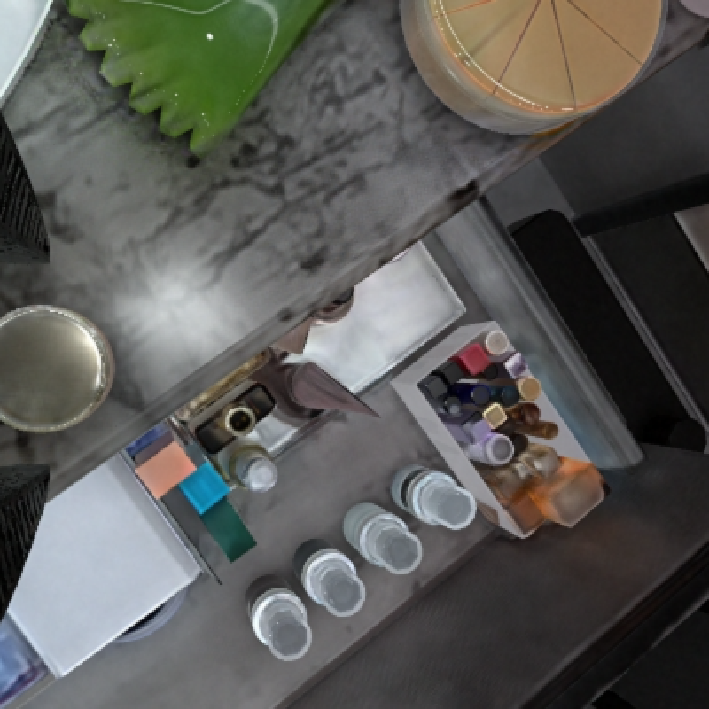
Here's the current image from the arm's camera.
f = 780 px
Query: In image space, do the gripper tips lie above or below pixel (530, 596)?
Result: above
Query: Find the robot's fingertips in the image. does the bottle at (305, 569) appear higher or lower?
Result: lower
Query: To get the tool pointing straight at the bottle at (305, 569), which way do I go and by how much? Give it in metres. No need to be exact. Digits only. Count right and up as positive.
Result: 0.01, -0.16
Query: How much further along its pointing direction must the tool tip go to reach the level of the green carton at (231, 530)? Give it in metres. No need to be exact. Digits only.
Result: 0.32
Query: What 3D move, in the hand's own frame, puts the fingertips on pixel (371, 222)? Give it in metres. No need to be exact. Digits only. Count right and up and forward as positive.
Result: 0.08, 0.05, 0.08
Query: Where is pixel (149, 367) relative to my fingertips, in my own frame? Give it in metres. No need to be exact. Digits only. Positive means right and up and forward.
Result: 0.01, 0.00, 0.05
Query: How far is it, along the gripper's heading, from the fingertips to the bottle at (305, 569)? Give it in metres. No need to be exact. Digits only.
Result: 0.40
